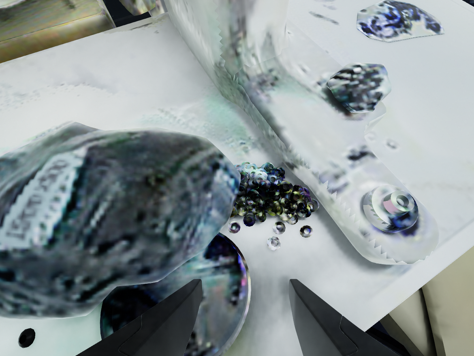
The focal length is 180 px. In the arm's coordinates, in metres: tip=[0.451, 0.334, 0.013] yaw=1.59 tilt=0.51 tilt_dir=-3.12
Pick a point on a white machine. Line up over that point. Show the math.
White machine: at (253, 28)
Spot straight below the gripper: (246, 284)
Gap right in the image: about 0.004 m
Gap up in the image: about 0.179 m
Image right, in the arm's axes = (cos(yaw), sin(yaw)) = (cos(1.59), sin(1.59)) = (-0.019, 1.000)
Image up, in the arm's axes = (-sin(yaw), cos(yaw)) = (-1.000, -0.019)
Move = gap right * image right + gap up * image up = 0.004 * (-0.019, 1.000) + 0.179 * (-1.000, -0.019) = (-0.179, 0.001) m
Target = tip + move = (0.451, 0.334) + (-0.179, 0.001) = (0.272, 0.335) m
Distance to move = sqrt((-0.179)^2 + 0.001^2) = 0.179 m
Lined up before the move (within 0.02 m)? 0.179 >= 0.02, so no
